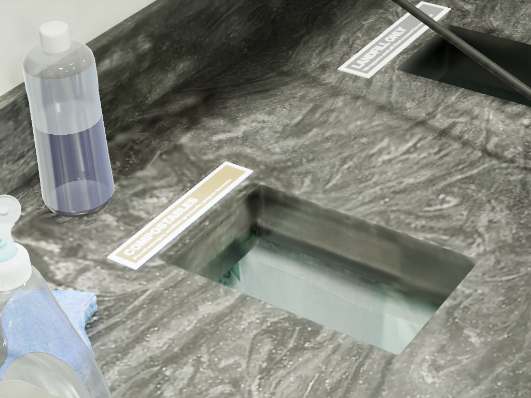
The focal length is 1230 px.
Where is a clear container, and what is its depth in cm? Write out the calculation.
Location: (71, 90)
Endpoints: (33, 133), (103, 123)
Size in the image = sqrt((103 - 33)^2 + (133 - 123)^2) = 71 px
Physical size ≈ 6.4 cm
Distance = focal length * physical size / size in the image = 1230 * 6.4 / 71 = 110.9 cm
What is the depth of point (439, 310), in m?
1.021
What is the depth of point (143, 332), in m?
1.013
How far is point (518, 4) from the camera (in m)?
1.482
